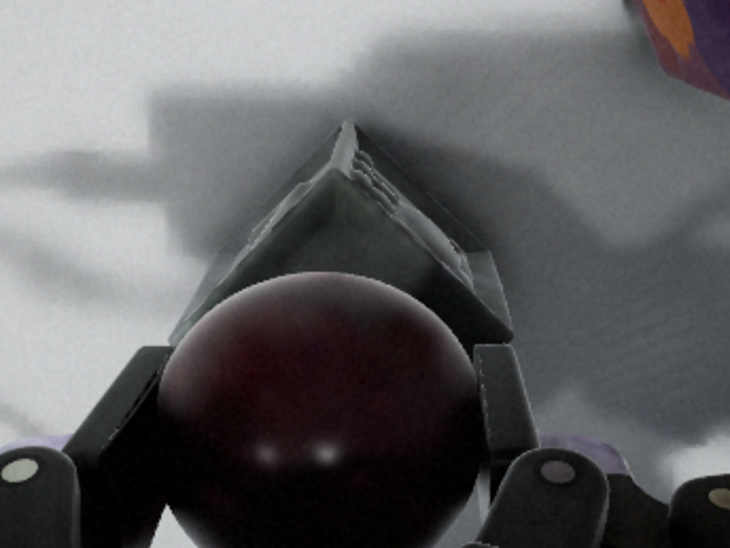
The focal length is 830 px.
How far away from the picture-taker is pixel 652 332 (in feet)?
0.768

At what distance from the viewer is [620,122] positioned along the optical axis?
214mm

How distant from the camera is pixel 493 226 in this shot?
22.5 cm

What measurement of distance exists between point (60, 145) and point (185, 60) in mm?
41

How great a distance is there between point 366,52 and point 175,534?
0.160 m

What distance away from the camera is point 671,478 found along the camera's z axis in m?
0.251

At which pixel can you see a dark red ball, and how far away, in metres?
(317, 398), 0.112 metres

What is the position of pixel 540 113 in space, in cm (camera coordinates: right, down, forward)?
(4.6, -4.2, 21.4)

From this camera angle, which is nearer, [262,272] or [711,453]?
[262,272]

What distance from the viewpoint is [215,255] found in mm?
226

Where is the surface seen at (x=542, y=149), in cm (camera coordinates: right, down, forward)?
(4.7, -3.3, 21.7)

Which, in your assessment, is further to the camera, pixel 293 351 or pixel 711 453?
pixel 711 453

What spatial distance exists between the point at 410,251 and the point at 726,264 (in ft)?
0.351

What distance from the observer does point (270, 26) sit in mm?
210

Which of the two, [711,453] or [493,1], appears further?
[711,453]

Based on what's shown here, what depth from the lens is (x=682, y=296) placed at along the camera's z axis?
0.754 feet

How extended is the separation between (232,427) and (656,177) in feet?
0.492

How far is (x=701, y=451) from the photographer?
24.7 centimetres
